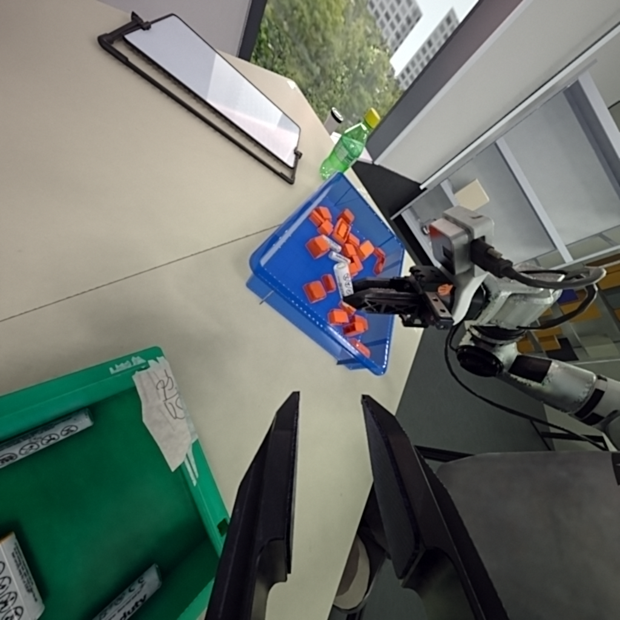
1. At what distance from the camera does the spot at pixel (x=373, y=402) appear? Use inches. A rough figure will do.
3
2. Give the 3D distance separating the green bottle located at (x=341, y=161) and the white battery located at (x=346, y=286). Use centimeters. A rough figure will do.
41
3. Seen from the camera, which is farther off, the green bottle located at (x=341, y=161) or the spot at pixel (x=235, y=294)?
green bottle located at (x=341, y=161)
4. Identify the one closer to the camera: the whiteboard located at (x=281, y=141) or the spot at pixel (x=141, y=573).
spot at pixel (x=141, y=573)
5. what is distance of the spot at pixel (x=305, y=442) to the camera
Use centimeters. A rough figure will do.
26
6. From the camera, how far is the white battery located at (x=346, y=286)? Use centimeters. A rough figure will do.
21
